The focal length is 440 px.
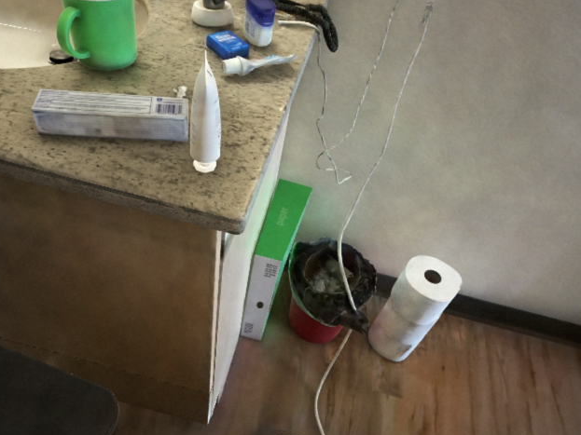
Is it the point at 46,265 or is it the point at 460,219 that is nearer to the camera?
the point at 46,265

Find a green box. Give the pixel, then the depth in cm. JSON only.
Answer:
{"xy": [268, 256], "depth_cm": 92.7}

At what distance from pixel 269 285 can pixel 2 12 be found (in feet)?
2.415

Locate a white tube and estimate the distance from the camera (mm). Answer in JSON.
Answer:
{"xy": [209, 120], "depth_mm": 377}

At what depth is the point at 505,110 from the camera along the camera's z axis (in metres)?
0.880

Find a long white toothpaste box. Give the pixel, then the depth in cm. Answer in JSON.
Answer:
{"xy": [157, 117], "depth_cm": 43.2}

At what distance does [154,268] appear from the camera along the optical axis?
54.0 centimetres

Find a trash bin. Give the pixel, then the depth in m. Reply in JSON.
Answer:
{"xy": [325, 319], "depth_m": 1.026}

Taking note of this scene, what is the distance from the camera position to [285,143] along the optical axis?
1051mm

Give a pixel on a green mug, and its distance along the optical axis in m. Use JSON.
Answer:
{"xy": [98, 25], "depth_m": 0.470}

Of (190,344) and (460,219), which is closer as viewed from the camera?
(190,344)

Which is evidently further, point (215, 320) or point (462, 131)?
point (462, 131)

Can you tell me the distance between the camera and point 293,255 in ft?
3.707

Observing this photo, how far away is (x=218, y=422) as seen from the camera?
1078 mm

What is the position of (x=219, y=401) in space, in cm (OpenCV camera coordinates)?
(-18.1, 47.0, 111.0)

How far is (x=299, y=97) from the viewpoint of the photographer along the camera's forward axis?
3.122ft

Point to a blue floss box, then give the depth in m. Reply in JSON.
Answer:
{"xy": [223, 47], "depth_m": 0.565}

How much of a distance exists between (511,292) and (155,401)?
1018 mm

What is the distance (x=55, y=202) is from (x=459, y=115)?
2.532ft

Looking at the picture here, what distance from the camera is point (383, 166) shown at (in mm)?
1042

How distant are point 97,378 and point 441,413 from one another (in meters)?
0.878

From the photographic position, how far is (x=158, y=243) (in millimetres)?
499

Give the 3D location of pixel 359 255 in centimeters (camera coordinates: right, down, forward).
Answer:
(18.4, 10.2, 116.4)
